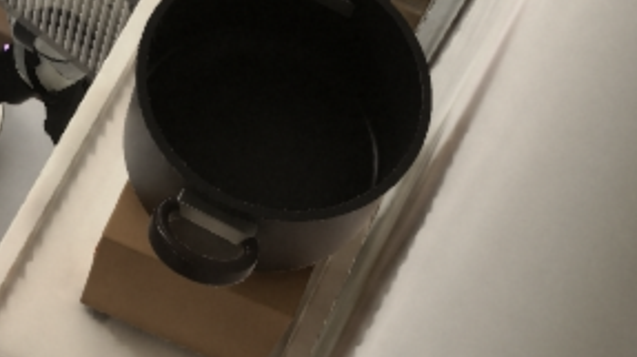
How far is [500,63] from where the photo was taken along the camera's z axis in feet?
5.228

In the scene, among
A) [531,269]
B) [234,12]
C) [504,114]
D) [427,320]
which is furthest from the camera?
[234,12]

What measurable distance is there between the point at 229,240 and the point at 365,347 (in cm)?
14.4

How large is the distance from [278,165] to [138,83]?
0.195 metres

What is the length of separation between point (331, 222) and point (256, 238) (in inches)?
2.53

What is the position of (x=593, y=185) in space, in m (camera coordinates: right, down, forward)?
(0.112, 0.003, 0.791)

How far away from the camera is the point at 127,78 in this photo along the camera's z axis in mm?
1856

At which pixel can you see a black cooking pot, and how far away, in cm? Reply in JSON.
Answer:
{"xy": [247, 56], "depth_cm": 169.5}

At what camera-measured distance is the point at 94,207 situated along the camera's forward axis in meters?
1.796

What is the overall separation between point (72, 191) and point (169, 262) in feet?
1.098

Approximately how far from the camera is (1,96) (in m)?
2.426

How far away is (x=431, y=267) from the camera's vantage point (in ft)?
4.200

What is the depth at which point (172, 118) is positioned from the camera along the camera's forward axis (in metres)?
1.655

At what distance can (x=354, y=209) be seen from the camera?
4.948ft

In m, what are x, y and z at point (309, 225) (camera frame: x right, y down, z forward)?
(-0.007, 0.037, 1.523)

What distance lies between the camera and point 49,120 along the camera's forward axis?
2429mm

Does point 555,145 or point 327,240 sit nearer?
point 555,145

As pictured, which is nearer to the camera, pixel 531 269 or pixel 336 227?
pixel 531 269
